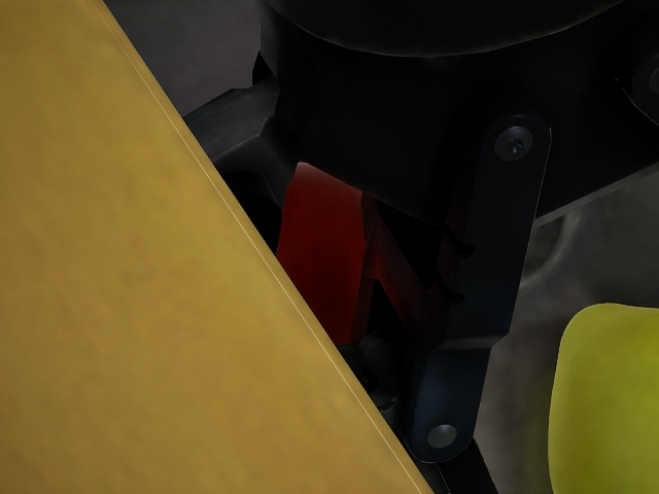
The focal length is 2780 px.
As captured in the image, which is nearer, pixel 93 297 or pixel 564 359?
pixel 93 297

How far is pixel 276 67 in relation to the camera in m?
0.40

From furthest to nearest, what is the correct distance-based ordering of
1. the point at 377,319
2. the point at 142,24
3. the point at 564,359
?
the point at 142,24 > the point at 564,359 > the point at 377,319

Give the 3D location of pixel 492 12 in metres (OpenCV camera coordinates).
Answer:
(0.021, -0.031, 0.365)

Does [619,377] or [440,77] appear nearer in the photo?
[440,77]

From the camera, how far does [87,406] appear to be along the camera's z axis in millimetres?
165

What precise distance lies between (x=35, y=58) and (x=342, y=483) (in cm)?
3.3

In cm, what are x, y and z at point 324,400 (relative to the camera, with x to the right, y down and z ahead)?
(0.0, 0.9, 16.6)

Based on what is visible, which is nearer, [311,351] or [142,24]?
[311,351]

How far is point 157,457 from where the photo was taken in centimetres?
16.4

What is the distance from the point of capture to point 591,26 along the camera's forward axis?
0.40m

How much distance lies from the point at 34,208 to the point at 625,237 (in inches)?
13.59

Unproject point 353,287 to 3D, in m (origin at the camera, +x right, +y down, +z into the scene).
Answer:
(0.004, 0.007, 0.468)

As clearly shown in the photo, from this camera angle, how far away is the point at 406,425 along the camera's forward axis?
43.1 centimetres

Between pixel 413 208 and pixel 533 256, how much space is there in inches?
3.87

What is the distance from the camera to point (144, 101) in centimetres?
17.3

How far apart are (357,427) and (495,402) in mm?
331

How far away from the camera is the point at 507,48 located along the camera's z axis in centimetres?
40.0

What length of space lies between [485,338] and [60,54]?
24.8cm

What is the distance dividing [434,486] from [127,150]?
279 mm

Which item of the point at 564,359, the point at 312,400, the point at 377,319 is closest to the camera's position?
the point at 312,400

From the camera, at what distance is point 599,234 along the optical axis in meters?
0.51

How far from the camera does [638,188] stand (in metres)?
0.51
